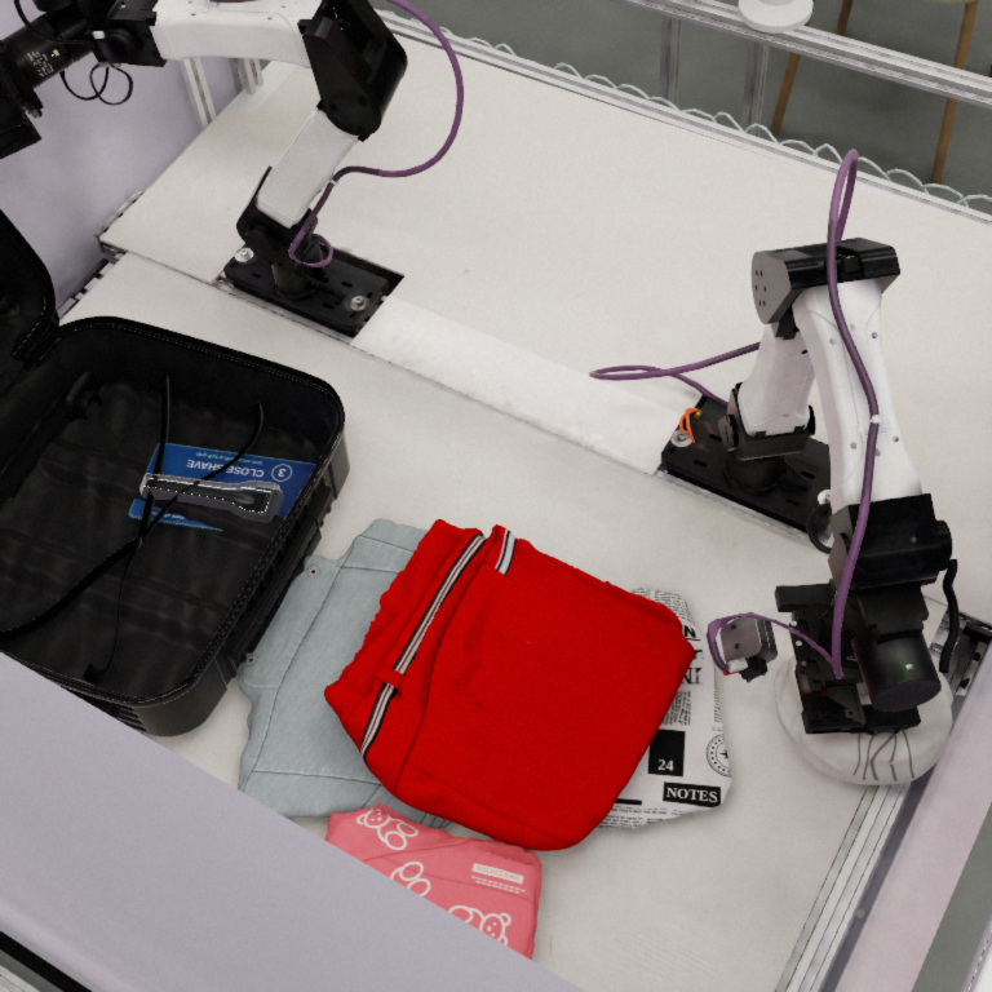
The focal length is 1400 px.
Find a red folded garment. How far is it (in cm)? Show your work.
Pixel: (477, 649)
Endpoints: (370, 622), (641, 757)
Apparent span = sqrt((641 - 370)**2 + (757 - 622)**2) = 303 px
Real span ~ 29.9 cm
Depth = focal length * real span / apparent span = 1400 * 29.9 / 303 = 138.2 cm
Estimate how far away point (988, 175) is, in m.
2.919
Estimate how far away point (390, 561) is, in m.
1.497
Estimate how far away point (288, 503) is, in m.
1.554
